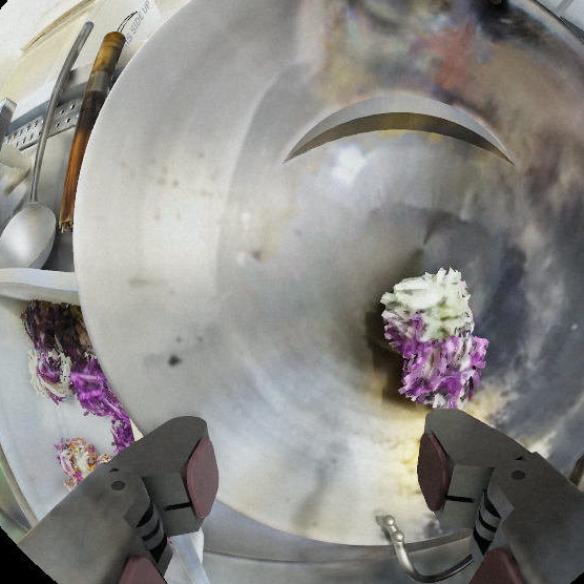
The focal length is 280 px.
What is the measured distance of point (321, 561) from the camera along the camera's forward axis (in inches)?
10.88

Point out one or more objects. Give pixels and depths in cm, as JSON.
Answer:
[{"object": "curved metal strip", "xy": [433, 113], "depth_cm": 18.2}, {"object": "long silver ladle", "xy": [39, 230], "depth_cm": 28.8}]

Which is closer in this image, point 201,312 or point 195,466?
point 195,466

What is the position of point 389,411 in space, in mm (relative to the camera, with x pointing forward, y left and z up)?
(229, -86, -110)

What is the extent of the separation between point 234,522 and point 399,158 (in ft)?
1.52

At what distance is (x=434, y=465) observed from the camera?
8.2 cm

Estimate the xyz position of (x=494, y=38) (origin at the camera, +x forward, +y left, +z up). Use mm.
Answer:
(118, -167, 211)

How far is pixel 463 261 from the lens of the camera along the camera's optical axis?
228mm

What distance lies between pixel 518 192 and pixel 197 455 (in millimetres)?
309

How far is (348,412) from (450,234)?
0.606 feet

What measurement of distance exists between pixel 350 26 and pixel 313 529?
1.241 feet

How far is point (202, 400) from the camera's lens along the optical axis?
7.00 inches

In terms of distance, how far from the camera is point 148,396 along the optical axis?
0.15 metres

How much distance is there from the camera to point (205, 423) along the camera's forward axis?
11.6 cm

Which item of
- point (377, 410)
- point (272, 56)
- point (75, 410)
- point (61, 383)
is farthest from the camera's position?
point (75, 410)

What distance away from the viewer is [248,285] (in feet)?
0.70

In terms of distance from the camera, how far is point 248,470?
0.17m

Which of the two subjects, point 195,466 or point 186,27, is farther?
point 186,27
